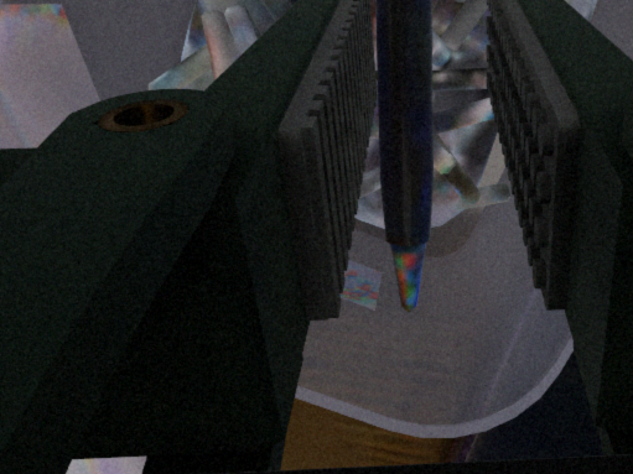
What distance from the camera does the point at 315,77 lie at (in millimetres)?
71

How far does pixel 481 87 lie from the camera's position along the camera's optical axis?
0.151 m

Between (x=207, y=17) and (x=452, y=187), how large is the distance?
0.231 feet

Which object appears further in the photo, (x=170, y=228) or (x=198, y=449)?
(x=198, y=449)

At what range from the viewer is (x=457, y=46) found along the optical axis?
5.96 inches

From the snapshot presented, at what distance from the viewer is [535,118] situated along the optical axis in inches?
2.41

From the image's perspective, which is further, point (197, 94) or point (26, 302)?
point (197, 94)

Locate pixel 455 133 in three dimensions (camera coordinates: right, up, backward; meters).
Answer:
(0.035, 0.026, -0.161)

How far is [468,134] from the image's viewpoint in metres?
0.163

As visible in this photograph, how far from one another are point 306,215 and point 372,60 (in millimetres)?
62

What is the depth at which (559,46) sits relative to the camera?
7.0cm

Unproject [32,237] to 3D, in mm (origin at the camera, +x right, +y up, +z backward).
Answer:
(-14, 0, -37)

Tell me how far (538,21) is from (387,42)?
59 mm

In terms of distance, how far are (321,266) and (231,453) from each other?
0.061 ft

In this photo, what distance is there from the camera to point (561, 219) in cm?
6.0

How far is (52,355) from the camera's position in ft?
0.093

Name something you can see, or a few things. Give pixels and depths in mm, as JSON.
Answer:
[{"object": "dark pen", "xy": [399, 154], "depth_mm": 141}]
